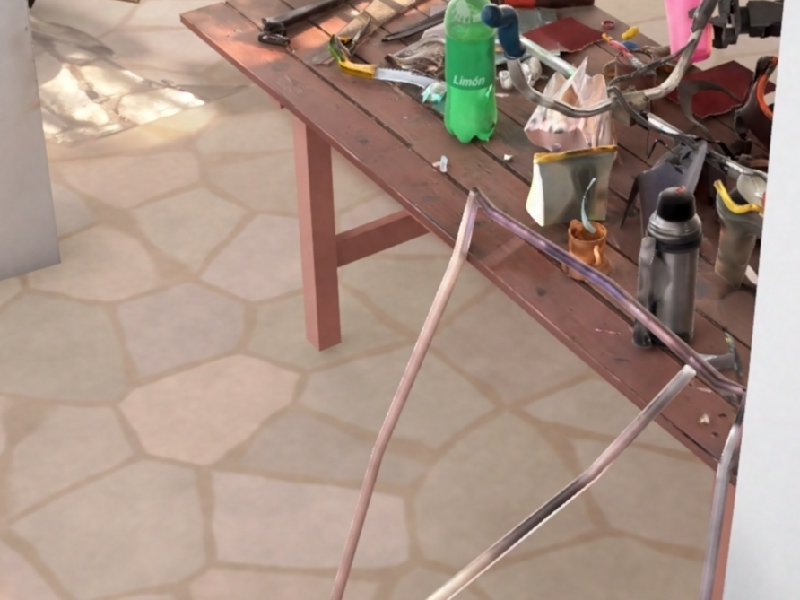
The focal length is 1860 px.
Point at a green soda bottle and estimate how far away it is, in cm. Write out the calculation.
Location: (463, 23)
Opposite edges: (444, 66), (495, 66)
Size in pixels = 495 - 444 = 51 px
Physical size ≈ 9.8 cm
Depth = focal length × physical size / size in pixels = 1860 × 9.8 / 51 = 357.4 cm
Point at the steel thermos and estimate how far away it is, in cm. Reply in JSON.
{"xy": [656, 290], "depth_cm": 299.6}
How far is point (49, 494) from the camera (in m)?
3.94
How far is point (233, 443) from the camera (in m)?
4.06
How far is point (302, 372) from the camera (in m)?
4.28
